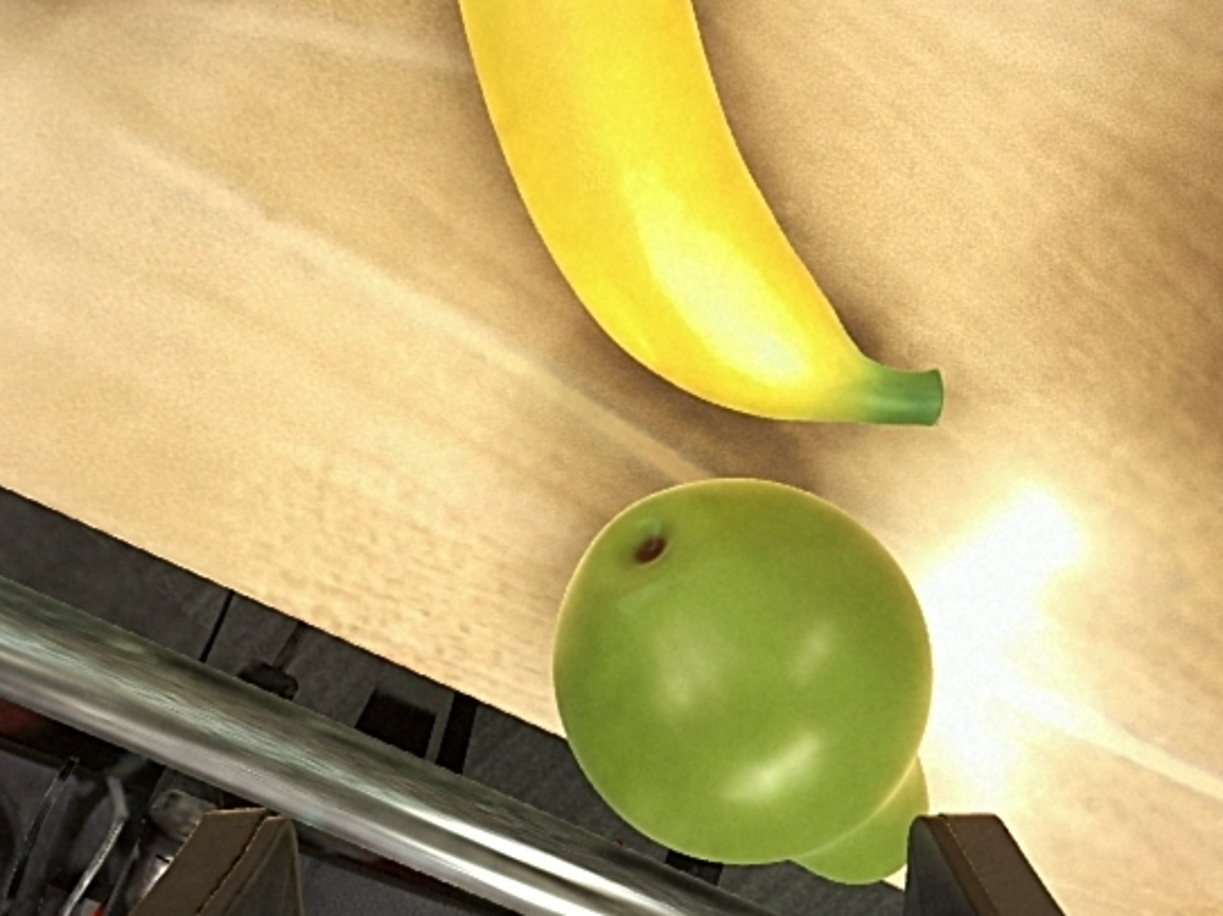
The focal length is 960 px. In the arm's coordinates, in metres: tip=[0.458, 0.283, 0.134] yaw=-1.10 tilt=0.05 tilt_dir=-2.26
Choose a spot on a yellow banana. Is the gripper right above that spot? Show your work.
Yellow banana: at (617, 224)
Going straight down, the gripper lands at: (598, 634)
Offset right in the image ≈ 0.003 m
Offset up in the image ≈ 0.061 m
Image right, in the arm's axes = (cos(yaw), sin(yaw)) = (cos(-1.10), sin(-1.10)) = (0.454, -0.891)
Image up, in the arm's axes = (-sin(yaw), cos(yaw)) = (0.891, 0.454)
Move = offset right * image right + offset up * image up = 0.003 * (0.454, -0.891) + 0.061 * (0.891, 0.454) = (0.056, 0.025) m
Target = tip + move = (0.458, 0.283) + (0.056, 0.025) = (0.514, 0.308) m
Length of the move = sqrt(0.056^2 + 0.025^2) = 0.061 m
Lined up (within 0.02 m)? 0.061 >= 0.02, so no
